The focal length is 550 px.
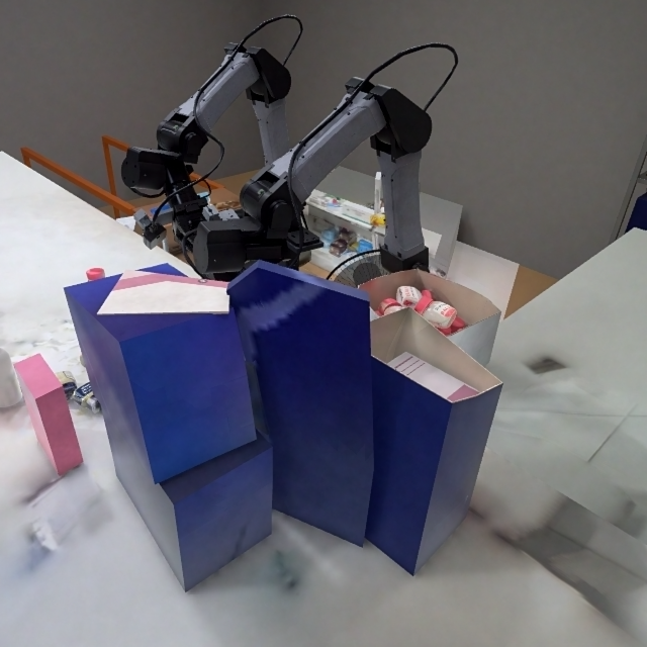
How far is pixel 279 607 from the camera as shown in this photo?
60.3cm

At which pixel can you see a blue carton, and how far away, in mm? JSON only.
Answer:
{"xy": [220, 490], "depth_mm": 576}

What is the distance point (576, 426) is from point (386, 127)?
60.7 cm

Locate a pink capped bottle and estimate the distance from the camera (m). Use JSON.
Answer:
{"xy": [446, 317], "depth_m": 0.751}

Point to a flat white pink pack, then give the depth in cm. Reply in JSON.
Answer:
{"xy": [165, 299], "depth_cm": 56.8}

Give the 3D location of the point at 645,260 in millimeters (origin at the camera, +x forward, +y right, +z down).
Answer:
(1574, 917, -180)

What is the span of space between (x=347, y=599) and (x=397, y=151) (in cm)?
63.3

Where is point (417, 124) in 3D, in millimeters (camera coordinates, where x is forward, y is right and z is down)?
(841, 142, -302)

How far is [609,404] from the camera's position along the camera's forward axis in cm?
102.7

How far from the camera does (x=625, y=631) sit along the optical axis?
59.7cm

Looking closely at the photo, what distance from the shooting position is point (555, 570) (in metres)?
0.655

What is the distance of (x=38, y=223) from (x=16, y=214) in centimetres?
9.7

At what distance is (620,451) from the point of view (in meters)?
0.926

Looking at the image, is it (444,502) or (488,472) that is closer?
(444,502)

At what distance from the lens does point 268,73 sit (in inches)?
43.99

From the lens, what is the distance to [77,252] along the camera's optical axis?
1.301 meters

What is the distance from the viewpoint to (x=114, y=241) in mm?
1361

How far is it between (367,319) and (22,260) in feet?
3.472

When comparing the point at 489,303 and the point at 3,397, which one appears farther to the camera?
the point at 3,397

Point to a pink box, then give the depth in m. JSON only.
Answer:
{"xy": [54, 411], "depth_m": 0.695}

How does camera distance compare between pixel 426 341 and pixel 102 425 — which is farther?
pixel 102 425
